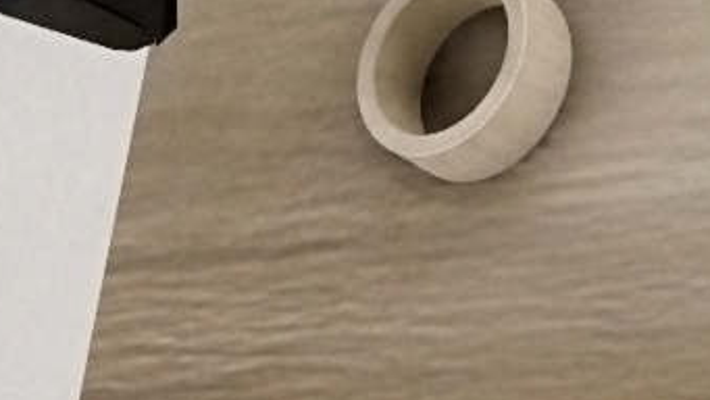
Find the depth of the wooden ring at (511, 134). I need it in centimeters. Answer: 89.5 cm
Distance of point (417, 330) from the lens? I need it in centimeters. Answer: 90.3 cm
Find the depth of point (615, 96). I need it in centimeters. Answer: 89.2 cm
Range to point (679, 378)? I need it in centimeters. Answer: 85.8 cm
What's the distance to point (561, 386) from the camera position? I need it in centimeters. Answer: 87.6 cm
How far apart are point (615, 96) and the wooden ring at (511, 134) in real space, point to point? I need it in centimeters. Answer: 2.1 cm
